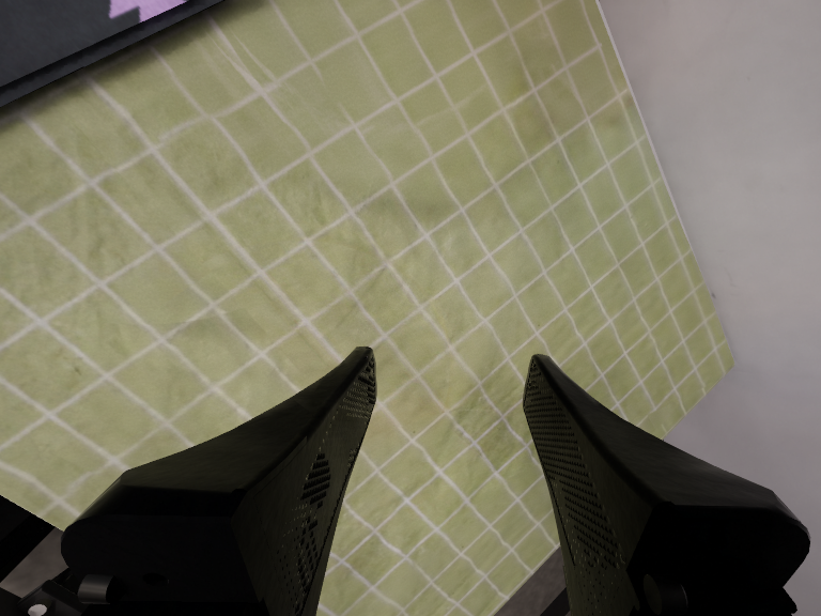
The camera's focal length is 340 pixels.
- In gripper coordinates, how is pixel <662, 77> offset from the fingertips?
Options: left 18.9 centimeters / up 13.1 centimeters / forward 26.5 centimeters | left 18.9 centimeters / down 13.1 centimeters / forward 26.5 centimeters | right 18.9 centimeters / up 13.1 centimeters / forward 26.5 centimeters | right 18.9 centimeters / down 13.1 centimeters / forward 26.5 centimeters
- right 18.9 centimeters / up 13.1 centimeters / forward 26.5 centimeters
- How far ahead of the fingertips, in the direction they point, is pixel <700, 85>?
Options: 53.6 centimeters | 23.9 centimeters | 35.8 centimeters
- 23.9 centimeters
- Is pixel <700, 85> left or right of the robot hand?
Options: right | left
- right
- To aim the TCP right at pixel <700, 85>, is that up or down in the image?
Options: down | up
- up
